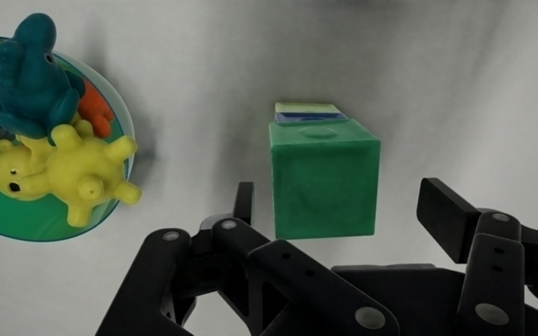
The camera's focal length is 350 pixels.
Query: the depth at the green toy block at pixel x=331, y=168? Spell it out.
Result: Seventeen centimetres.
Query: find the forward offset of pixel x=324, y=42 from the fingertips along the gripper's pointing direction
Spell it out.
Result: Seventeen centimetres.
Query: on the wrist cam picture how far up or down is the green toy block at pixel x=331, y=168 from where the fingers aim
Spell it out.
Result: Up by one centimetre.
